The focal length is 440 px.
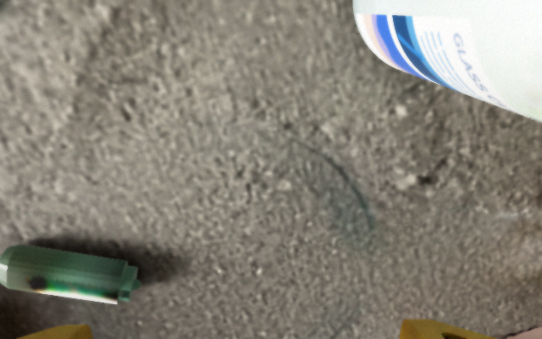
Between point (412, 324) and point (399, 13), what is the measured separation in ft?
0.366

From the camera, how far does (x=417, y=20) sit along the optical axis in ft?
0.461

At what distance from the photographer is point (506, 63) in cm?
10.3

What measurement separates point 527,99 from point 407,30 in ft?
0.186

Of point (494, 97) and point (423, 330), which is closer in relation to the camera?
point (423, 330)

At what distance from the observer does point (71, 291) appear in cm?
24.3

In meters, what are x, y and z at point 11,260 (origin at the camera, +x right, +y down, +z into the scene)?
(-0.140, 0.049, 0.235)

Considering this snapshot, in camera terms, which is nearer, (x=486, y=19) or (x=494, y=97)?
(x=486, y=19)

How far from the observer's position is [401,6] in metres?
0.151

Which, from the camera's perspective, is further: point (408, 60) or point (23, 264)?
point (23, 264)

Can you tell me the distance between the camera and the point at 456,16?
4.52 inches

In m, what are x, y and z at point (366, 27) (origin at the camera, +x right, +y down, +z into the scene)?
(0.044, -0.065, 0.201)

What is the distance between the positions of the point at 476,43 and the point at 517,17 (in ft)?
0.049

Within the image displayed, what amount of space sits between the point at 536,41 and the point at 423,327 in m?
0.065

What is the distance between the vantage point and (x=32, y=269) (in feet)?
0.776

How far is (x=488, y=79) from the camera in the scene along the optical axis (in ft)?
0.374

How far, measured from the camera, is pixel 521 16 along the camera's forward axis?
9.4cm

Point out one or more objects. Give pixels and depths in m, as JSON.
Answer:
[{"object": "small green cylinder", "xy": [54, 278], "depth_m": 0.239}]
